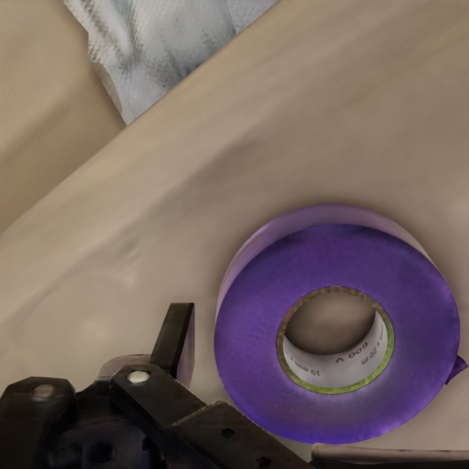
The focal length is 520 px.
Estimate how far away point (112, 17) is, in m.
0.281
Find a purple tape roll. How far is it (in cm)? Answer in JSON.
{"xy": [400, 279], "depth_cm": 14.6}
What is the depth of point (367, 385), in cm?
15.6
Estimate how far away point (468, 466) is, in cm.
9.1
